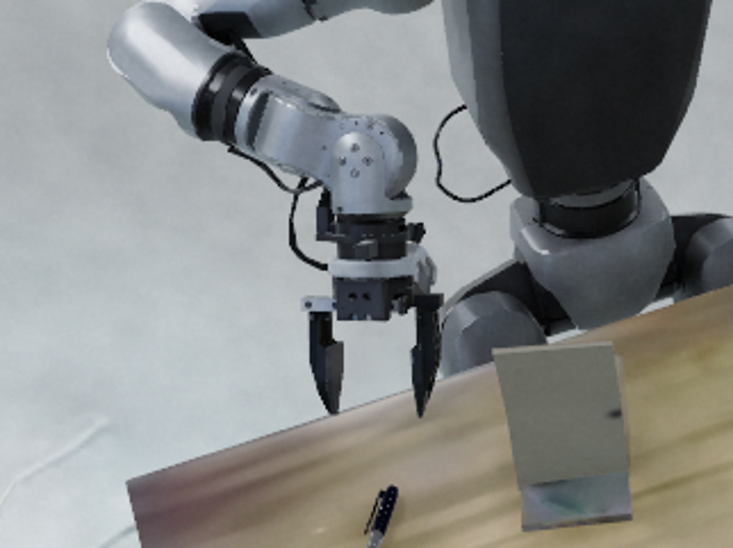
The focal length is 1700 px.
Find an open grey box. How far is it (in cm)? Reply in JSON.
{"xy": [581, 417], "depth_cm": 117.7}
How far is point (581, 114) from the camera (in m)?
1.334
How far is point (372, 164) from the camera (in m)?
1.159
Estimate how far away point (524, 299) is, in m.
1.508
